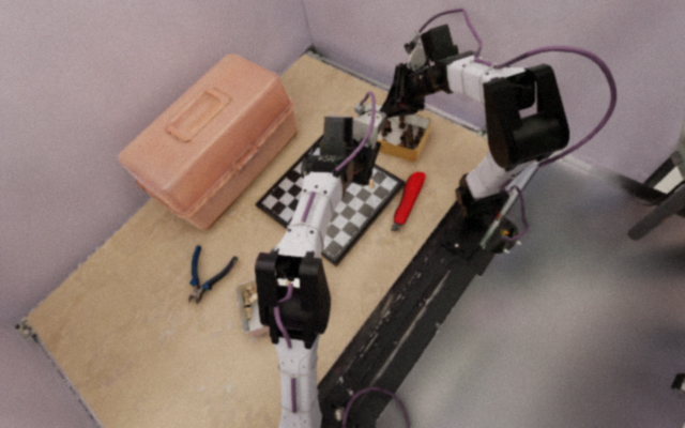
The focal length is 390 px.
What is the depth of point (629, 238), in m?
0.852
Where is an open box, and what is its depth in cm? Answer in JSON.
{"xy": [250, 329], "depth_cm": 88.5}
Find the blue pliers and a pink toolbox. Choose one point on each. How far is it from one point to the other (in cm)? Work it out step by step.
Blue pliers: at (197, 292), depth ≈ 93.5 cm
Pink toolbox: at (219, 113), depth ≈ 92.0 cm
Difference in the image plane ≈ 43.3 cm
Depth difference = 93.5 - 92.0 = 1.5 cm
Straight-line distance = √(difference in the image plane² + depth difference²) = √(43.3² + 1.5²) = 43.3 cm
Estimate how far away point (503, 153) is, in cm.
55.8
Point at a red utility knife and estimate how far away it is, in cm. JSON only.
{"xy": [400, 216], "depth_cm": 95.1}
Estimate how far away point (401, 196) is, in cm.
99.3
